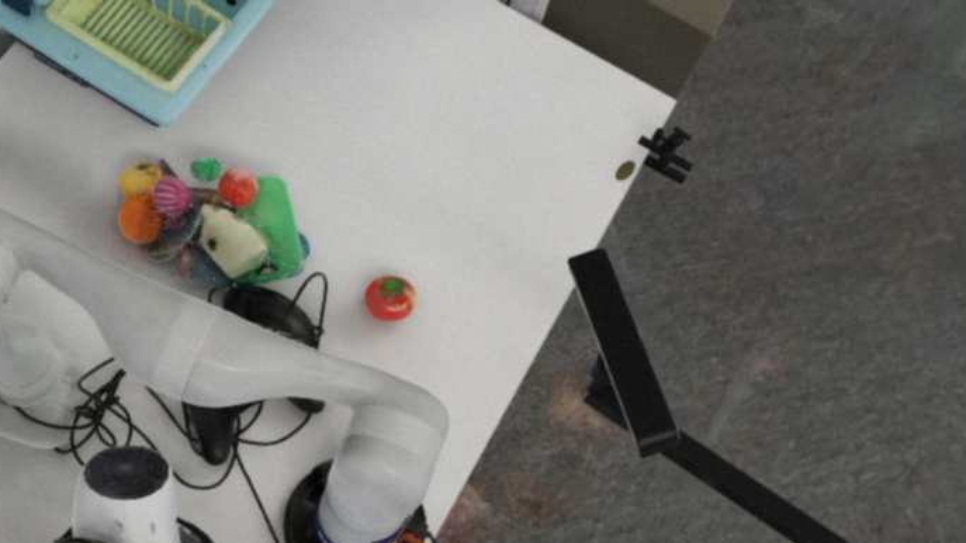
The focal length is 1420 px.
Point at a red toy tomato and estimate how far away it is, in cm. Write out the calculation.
Position in the image: (385, 296)
Opposite edges: (364, 298), (416, 298)
Size in the image = 416 - 364 = 52 px
True size ≈ 6.2 cm
Distance from the camera = focal length · true size / size in the image = 1420 · 6.2 / 52 = 169.3 cm
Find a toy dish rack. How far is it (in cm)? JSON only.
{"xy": [82, 9], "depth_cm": 173.9}
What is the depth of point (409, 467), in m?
1.290
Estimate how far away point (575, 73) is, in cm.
192.8
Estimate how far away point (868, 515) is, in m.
2.558
